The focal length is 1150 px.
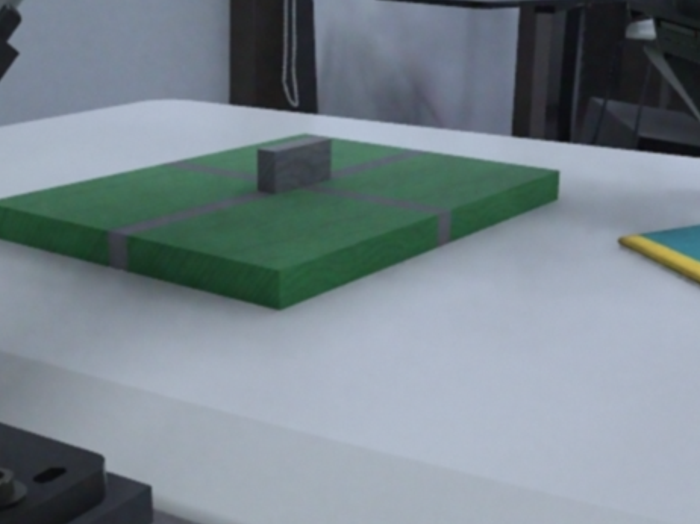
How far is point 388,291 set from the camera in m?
0.575

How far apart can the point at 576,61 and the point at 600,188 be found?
179.4cm

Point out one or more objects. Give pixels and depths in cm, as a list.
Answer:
- lid (312, 197): 68.1 cm

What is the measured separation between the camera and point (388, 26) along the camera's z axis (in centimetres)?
224.5

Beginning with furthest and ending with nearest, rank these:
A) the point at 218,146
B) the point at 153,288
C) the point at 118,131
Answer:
the point at 118,131 > the point at 218,146 > the point at 153,288

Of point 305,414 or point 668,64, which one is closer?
point 305,414

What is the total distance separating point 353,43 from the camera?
2.105 m

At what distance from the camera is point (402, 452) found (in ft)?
1.309

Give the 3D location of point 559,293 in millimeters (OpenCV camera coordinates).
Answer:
(106, 16, 577)

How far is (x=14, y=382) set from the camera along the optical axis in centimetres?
47.0

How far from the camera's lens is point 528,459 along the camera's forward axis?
39.5cm

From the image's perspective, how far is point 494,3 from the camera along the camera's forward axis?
5.962ft

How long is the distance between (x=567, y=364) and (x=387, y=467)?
4.81 inches

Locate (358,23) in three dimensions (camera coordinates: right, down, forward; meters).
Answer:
(0.015, -0.438, 2.116)

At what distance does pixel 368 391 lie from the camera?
0.451 meters

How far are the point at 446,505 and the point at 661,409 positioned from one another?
11.0 centimetres

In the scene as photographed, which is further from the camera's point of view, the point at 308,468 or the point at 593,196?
the point at 593,196

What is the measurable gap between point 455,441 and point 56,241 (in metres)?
0.305
